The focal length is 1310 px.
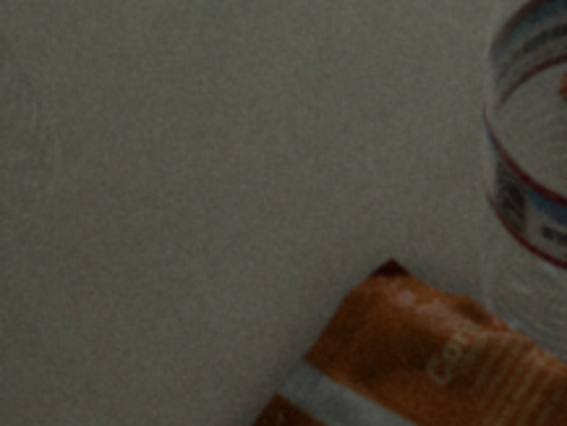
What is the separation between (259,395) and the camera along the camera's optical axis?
16.79 inches

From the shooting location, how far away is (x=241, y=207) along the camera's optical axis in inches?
17.98

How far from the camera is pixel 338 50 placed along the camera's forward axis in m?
0.479

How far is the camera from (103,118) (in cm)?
47.9

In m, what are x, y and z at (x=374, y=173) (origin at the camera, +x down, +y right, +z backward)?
(-0.014, 0.032, -0.456)

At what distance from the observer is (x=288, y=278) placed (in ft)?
1.453

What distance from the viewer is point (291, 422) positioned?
406 mm

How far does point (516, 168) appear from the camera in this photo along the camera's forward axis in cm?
29.8

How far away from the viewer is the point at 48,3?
503 mm

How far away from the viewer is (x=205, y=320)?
440 millimetres
